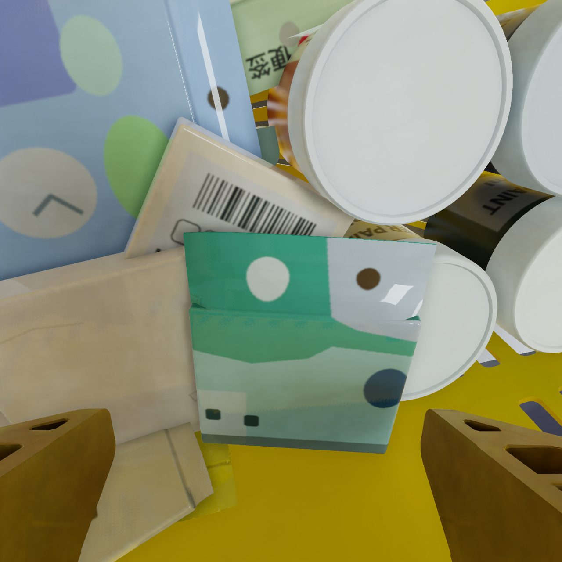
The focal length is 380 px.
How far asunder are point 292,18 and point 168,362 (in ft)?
0.357

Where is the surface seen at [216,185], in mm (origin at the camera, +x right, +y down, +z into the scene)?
(-17, -25, 101)

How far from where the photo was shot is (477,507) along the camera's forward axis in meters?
0.069

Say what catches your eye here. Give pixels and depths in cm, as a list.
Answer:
- green card package (337,348): 10.6 cm

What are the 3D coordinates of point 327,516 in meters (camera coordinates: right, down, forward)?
(0.014, 0.072, 0.118)

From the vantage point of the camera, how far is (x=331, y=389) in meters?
0.114

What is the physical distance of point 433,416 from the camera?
8.6 cm

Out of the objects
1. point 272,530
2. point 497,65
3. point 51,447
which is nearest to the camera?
point 51,447

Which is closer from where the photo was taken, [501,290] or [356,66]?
[356,66]

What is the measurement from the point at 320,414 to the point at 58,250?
9.2 cm

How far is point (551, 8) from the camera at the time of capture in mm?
97

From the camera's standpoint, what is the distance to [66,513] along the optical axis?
7.5 centimetres

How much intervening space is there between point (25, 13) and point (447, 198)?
115 millimetres

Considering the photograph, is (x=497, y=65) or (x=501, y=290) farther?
(x=501, y=290)

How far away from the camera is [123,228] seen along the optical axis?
112 millimetres

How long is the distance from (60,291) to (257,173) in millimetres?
59

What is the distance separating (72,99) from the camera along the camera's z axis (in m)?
0.100

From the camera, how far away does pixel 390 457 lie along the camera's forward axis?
0.423ft
